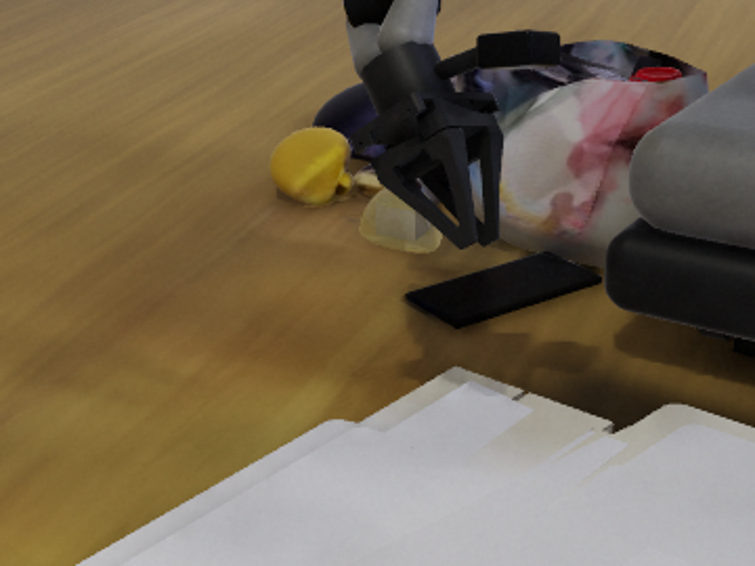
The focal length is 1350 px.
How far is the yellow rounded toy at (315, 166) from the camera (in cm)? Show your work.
Physical size ~ 9.0 cm
Edges: (270, 172), (349, 162)
Apparent size = sqrt((349 - 270)**2 + (172 - 162)**2) = 80 px
Distance = focal length * physical size / apparent size = 1350 * 9.0 / 80 = 151.9 cm
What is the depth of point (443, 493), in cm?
91.0
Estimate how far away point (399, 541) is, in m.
0.862
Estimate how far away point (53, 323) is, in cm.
123.1
